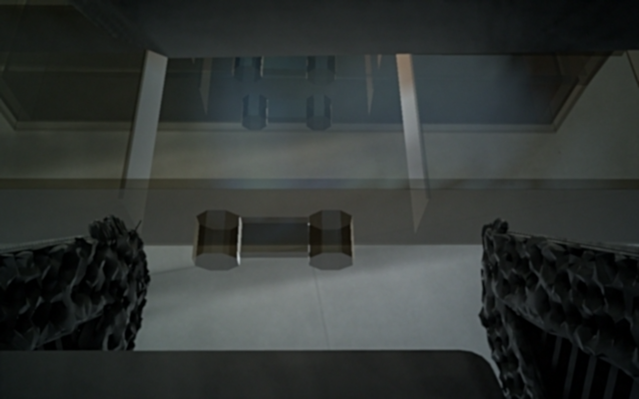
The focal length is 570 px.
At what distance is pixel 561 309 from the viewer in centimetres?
8.1

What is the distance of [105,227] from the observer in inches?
3.86

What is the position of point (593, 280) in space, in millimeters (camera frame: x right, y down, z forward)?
(34, 10, 71)

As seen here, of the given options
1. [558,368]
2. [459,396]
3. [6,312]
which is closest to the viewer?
[459,396]

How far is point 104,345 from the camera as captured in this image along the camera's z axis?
0.097 m

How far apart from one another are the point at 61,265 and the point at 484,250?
76mm

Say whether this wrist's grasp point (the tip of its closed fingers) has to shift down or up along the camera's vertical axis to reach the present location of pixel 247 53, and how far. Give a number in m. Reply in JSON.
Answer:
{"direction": "up", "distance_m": 0.018}

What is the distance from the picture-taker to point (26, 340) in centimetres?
7.2

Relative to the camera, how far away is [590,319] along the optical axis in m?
0.073

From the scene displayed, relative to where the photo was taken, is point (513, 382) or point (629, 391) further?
point (513, 382)

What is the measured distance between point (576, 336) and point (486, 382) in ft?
0.163

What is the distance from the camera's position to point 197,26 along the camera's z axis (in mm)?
20

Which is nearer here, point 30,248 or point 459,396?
point 459,396

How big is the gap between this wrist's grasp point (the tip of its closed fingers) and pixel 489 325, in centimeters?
3.7

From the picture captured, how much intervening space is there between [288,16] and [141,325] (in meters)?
0.104

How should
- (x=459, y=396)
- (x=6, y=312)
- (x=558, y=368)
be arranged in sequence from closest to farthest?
1. (x=459, y=396)
2. (x=6, y=312)
3. (x=558, y=368)

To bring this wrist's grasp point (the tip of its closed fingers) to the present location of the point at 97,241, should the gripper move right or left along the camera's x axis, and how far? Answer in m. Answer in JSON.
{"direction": "left", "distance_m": 0.034}

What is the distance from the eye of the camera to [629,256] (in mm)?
65

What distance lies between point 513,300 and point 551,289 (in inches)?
0.63

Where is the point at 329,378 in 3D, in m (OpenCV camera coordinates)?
(0.001, 0.010, 0.032)

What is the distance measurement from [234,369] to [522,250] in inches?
2.84

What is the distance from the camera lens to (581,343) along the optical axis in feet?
0.237

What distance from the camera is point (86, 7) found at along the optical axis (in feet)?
0.067

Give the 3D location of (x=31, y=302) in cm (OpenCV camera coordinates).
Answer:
(-3.7, 1.3, 7.3)

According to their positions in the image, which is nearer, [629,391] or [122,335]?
[629,391]

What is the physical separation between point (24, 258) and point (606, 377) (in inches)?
3.08

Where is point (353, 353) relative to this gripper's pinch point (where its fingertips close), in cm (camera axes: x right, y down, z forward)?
(0.4, -0.3, -8.3)
